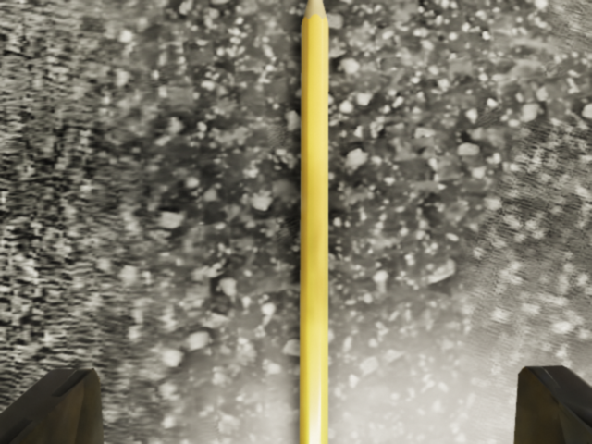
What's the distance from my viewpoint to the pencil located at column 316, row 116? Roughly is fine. 12 centimeters
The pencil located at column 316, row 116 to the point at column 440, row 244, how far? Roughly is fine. 5 centimeters
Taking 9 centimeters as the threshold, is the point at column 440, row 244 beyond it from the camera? Yes
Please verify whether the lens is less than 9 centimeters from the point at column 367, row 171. No
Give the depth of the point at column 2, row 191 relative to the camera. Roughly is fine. 13 centimeters
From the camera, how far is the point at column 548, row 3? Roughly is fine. 13 centimeters
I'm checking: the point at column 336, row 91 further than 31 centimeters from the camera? No
